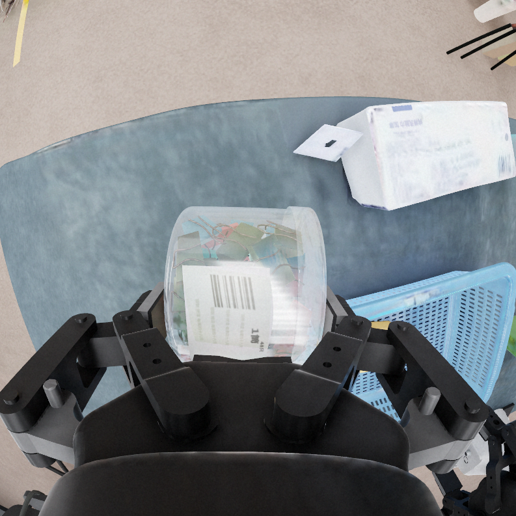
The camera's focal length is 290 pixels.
pointing at the spot at pixel (206, 114): required horizontal and vertical move
Use cm. Reply in plain English. Answer: Move 4.3 cm left and 13.3 cm up.
Check whether the blue basket at (430, 291) lies right of the TCP. Answer: Yes.
How much distance separates the camera from the blue basket at (430, 291)? Use cm. Reply in plain English. Answer: 26.4 cm, roughly.
